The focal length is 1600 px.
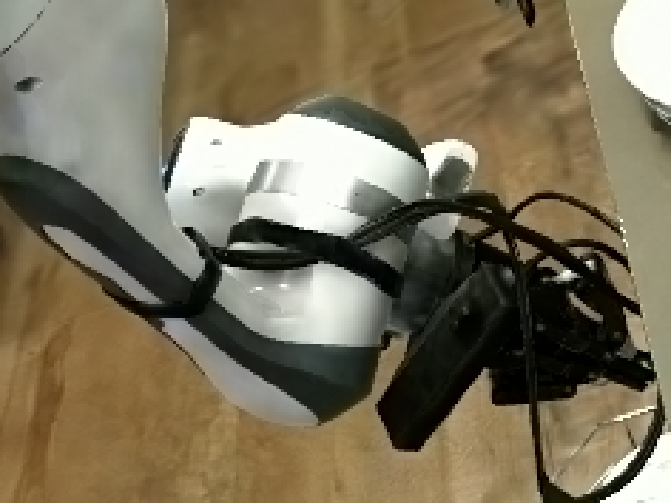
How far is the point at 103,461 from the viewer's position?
2.447 metres

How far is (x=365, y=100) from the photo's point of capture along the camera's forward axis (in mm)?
2927

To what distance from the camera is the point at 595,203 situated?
7.977 ft

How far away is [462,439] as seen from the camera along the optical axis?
2162 millimetres

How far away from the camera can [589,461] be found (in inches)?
79.92

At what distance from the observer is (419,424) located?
981 mm

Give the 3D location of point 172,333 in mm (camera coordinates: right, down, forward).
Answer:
(-83, 43, 851)

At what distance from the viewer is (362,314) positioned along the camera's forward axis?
0.880m

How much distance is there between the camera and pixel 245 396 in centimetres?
87.9

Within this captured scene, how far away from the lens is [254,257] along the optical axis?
2.804 feet
